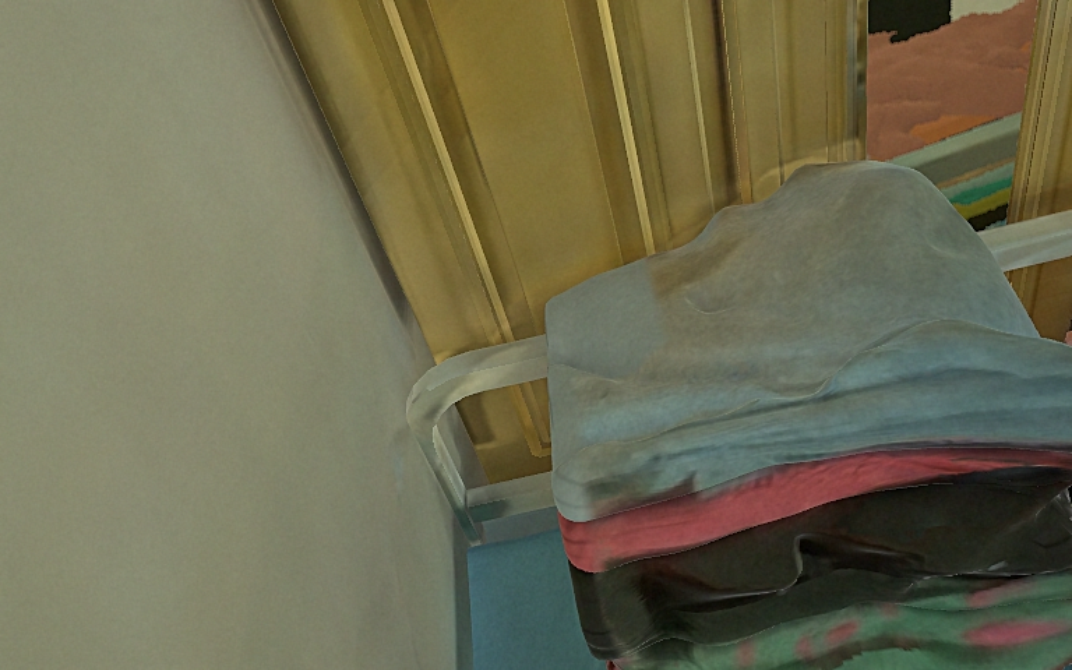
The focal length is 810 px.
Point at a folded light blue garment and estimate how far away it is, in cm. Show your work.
Pixel: (729, 328)
Endpoints: (547, 363), (1017, 297)
Span in the image = sqrt((1017 - 547)^2 + (363 - 297)^2) = 475 px
Actual span ≈ 30.8 cm
Depth = focal length * actual span / span in the image = 810 * 30.8 / 475 = 52.5 cm
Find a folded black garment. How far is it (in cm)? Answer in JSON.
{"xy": [824, 547], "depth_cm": 46.6}
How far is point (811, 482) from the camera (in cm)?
43.2
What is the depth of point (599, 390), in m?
0.531
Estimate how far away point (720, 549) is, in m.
0.438
